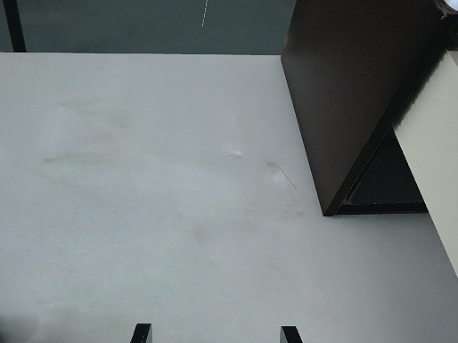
How far should the hand move laterally to line up with the spot at pixel (294, 124)?
Answer: Should be 10 centimeters right.
How far should you strafe to line up with the spot at pixel (401, 219)?
Answer: 19 centimeters right.
In the wrist camera image, does the gripper need to move up or down to point straight at the spot at pixel (294, 124)?
Answer: Nudge it up.
